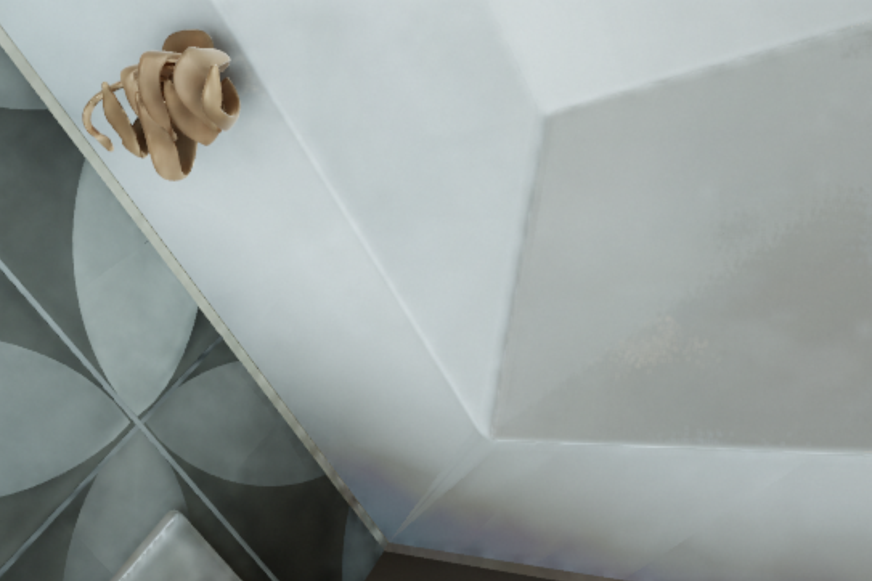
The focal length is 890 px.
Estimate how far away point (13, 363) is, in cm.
36.1
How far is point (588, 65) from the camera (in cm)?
37.0
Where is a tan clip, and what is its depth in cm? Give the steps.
Location: (171, 89)
Endpoints: (128, 65), (213, 142)
Span in pixels = sqrt((213 - 128)^2 + (142 - 65)^2) = 115 px
Real span ≈ 3.5 cm
Depth = focal length * real span / span in pixels = 890 * 3.5 / 115 = 27.1 cm
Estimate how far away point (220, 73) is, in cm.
30.7
